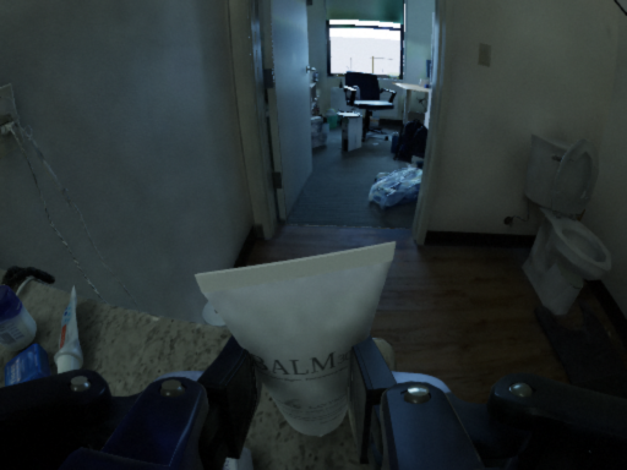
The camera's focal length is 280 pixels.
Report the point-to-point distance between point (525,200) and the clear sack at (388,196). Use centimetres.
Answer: 98.3 centimeters
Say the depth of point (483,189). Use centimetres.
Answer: 136.6 centimeters
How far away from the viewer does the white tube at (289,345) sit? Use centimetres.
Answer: 6.2 centimeters
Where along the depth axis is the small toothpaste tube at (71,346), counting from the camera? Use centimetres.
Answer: 13.5 centimeters
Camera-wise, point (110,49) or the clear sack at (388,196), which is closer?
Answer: Point (110,49)
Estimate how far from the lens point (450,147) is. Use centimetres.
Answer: 126.0 centimeters
